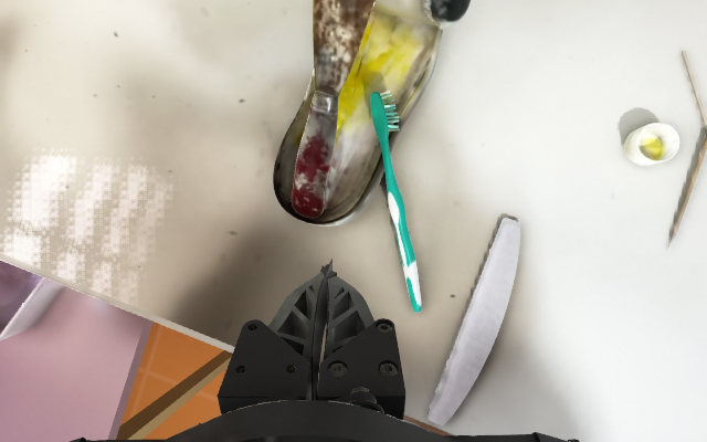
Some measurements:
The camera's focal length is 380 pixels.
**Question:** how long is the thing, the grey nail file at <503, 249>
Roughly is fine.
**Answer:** 18 centimeters

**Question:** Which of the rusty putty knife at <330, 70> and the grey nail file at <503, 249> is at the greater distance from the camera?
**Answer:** the grey nail file

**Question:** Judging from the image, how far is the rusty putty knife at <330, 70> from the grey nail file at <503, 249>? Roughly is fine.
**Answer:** 20 centimeters

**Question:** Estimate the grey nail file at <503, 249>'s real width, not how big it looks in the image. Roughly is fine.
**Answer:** 3 centimeters

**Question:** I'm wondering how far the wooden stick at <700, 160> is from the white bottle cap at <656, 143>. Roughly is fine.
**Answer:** 3 centimeters

